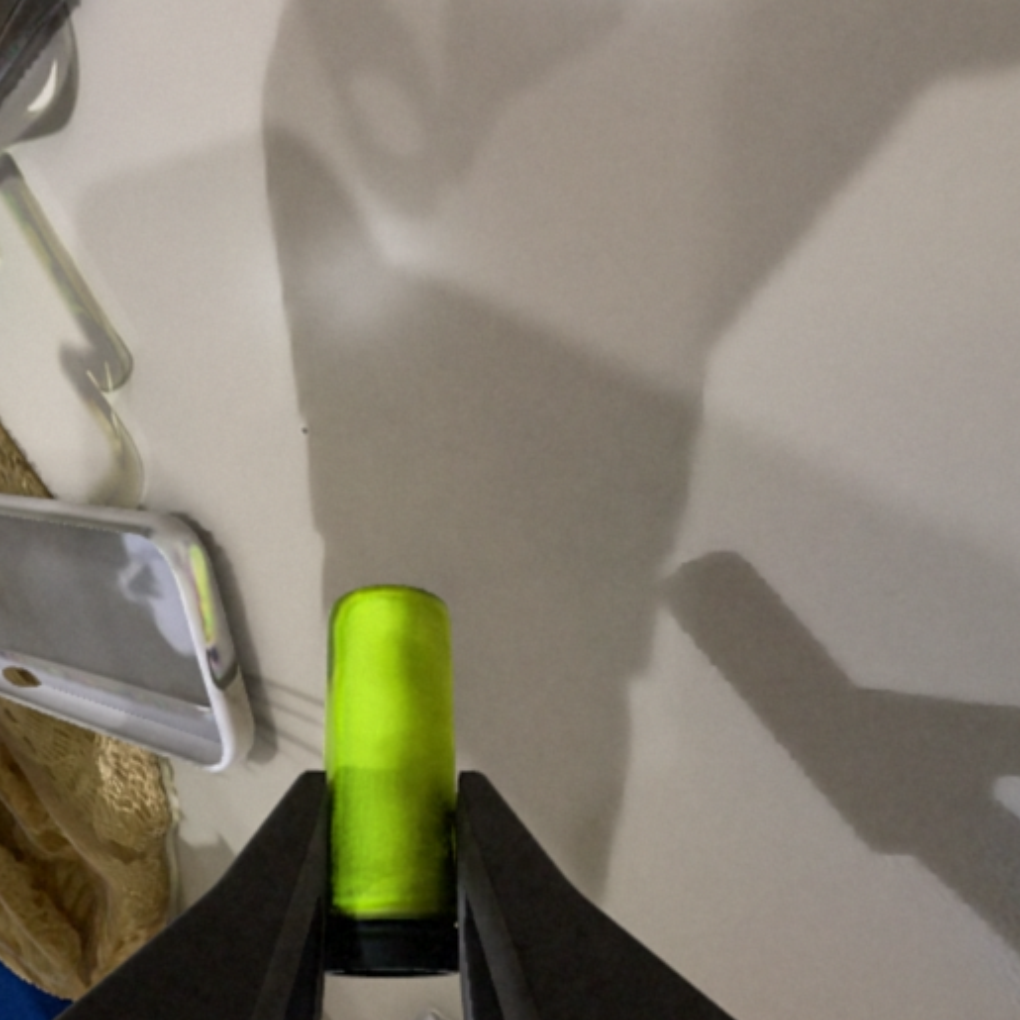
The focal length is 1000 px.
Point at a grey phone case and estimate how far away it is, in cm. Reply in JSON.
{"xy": [159, 620], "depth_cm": 26.9}
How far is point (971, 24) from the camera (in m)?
0.11
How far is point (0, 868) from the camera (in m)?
0.38
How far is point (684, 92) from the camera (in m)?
0.14
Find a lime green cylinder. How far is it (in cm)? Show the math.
Location: (381, 694)
Opposite edges: (391, 584), (391, 977)
Apparent size = 977 - 584 = 393 px
Physical size ≈ 4.8 cm
Depth = focal length * physical size / apparent size = 1000 * 4.8 / 393 = 12.2 cm
